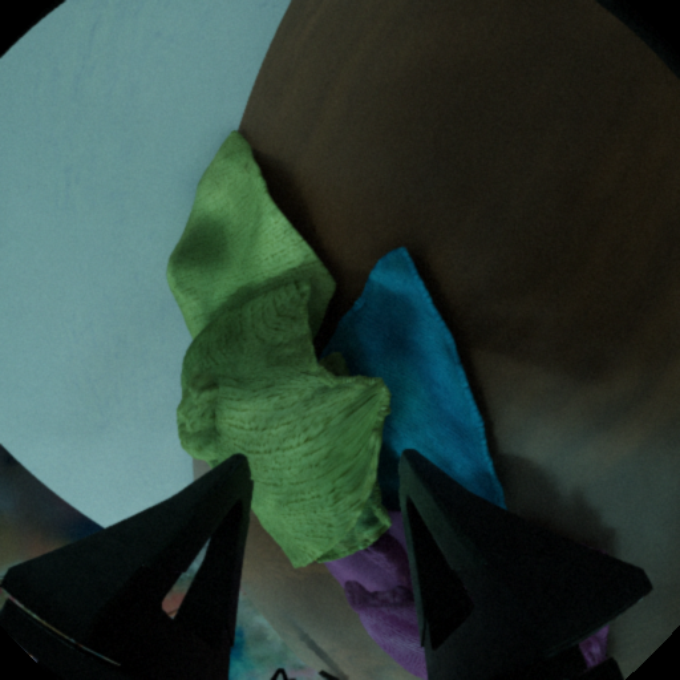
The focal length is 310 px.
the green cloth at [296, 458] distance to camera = 0.136 meters.
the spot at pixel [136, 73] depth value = 0.132 meters.
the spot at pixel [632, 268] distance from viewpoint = 0.067 meters.
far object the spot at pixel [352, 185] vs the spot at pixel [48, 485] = The spot at pixel [48, 485].
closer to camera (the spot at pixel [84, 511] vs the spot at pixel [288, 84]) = The spot at pixel [288, 84].
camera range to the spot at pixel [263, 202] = 0.169 meters.
